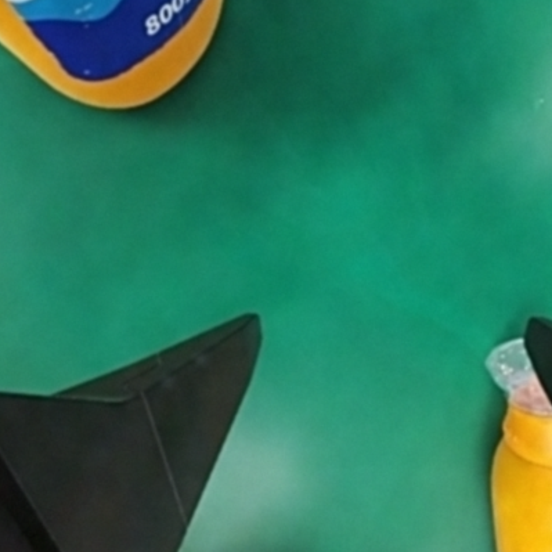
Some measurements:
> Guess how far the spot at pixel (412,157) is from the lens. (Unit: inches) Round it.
7 in
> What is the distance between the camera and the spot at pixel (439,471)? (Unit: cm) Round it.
18 cm
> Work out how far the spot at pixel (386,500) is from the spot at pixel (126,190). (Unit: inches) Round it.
8 in
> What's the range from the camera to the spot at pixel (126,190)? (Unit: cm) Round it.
17 cm
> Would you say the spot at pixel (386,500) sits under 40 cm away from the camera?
yes
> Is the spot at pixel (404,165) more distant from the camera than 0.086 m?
yes
